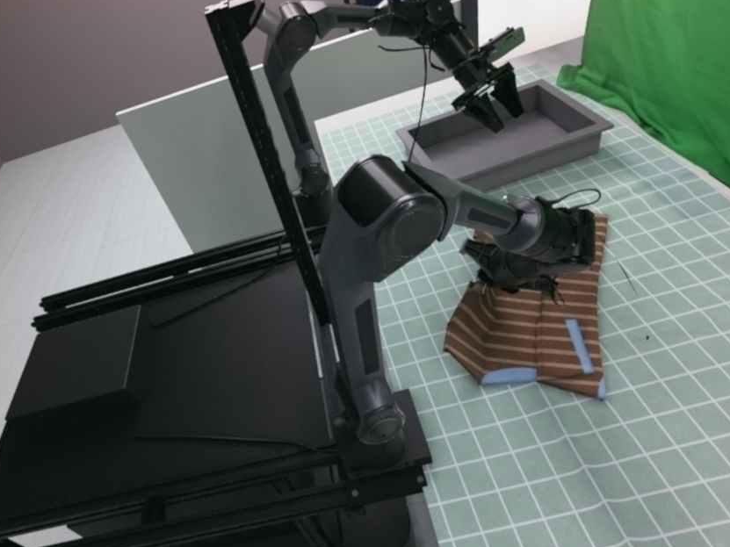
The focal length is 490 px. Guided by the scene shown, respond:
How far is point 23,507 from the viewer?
0.786 meters

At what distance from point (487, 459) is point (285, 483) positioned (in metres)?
0.340

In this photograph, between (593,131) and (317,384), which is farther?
(593,131)

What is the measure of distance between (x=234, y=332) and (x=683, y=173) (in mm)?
937

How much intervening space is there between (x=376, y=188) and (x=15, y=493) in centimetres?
89.5

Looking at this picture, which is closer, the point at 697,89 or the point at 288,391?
the point at 288,391

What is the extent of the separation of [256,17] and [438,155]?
0.752 m

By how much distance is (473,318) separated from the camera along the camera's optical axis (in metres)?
0.830

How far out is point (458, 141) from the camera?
1.300 metres

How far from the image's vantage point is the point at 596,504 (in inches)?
25.22

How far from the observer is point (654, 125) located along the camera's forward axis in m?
1.183

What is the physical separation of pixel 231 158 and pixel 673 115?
4.256 feet

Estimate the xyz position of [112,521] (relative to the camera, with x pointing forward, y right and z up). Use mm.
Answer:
(947, -535, -527)

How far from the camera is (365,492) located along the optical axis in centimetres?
68.8

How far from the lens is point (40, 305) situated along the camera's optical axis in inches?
46.17

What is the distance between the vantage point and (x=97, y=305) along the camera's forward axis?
1125 mm

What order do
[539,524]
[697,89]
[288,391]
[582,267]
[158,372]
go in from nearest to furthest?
[582,267] → [539,524] → [288,391] → [158,372] → [697,89]

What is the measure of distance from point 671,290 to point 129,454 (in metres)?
0.965

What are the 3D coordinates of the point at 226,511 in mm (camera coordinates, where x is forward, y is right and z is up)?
(709, -214, -366)

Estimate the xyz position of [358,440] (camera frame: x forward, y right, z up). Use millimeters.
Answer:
(639, -11, -221)

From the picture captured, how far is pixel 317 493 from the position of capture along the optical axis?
71.2 cm

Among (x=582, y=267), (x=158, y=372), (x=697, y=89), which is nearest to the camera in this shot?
(x=582, y=267)

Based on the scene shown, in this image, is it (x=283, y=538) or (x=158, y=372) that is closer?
(x=158, y=372)
